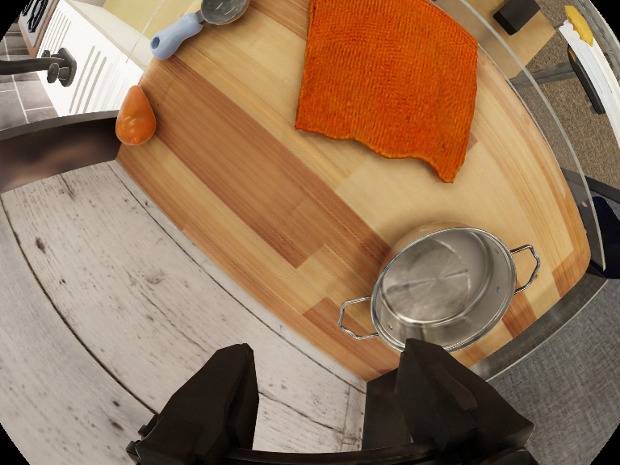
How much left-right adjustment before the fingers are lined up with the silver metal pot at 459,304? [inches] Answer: 4.2 in to the right or so.
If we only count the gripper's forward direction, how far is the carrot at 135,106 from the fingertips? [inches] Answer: Something like 2.6 in.
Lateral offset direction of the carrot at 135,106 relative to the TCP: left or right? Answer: Left, no doubt.
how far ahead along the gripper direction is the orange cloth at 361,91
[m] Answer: About 0.052 m, forward only.
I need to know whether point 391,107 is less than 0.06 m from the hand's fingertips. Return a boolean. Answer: False
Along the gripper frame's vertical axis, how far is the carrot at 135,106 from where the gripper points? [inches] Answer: You'd move 5.2 in up.
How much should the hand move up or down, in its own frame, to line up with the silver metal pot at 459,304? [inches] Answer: Go 0.5 in down.
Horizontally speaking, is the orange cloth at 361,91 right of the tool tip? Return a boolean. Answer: True
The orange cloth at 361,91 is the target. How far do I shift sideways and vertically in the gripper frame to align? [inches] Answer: Go 0.8 in to the right and 4.8 in up.
